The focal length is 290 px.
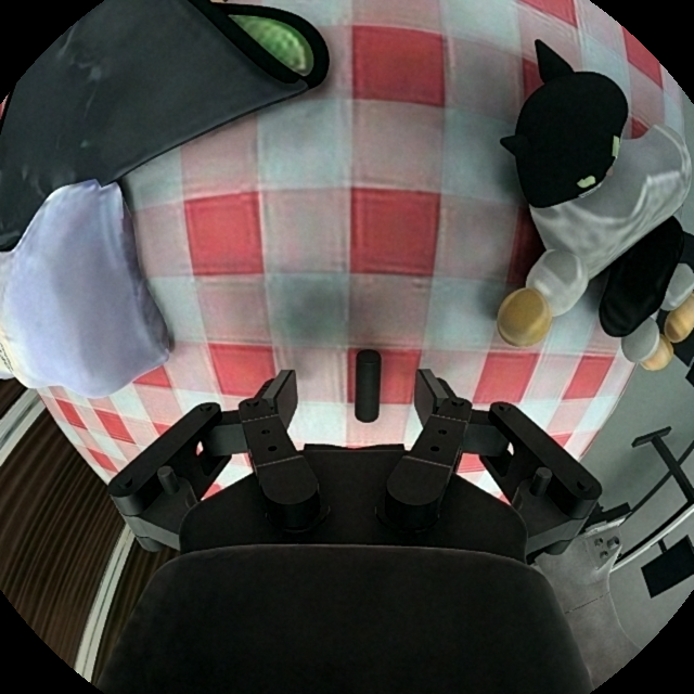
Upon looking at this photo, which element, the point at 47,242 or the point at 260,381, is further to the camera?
the point at 260,381

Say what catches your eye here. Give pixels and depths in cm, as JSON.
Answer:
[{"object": "light purple package", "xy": [76, 238], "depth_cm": 9.2}, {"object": "black cylinder", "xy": [371, 407], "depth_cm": 16.0}]

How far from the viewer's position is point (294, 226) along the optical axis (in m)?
0.124

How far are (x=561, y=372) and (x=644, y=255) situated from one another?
0.325 feet

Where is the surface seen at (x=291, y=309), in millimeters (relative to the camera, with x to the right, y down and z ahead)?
(-28, -19, 146)

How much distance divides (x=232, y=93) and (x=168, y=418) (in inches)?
8.59

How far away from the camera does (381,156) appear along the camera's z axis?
10.6cm

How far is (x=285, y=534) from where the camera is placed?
52mm

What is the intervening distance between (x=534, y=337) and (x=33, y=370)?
0.886 ft

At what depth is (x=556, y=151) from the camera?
0.065 metres

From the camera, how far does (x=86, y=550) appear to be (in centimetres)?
40.6

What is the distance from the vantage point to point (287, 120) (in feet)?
0.320

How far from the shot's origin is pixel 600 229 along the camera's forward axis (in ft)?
0.269

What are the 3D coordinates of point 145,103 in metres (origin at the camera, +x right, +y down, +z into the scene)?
(-0.087, -0.105, 0.072)

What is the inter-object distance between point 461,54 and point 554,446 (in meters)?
0.161

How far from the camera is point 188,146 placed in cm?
10.1

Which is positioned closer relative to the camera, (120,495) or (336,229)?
(120,495)

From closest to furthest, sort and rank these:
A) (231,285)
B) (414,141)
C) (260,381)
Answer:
(414,141) < (231,285) < (260,381)
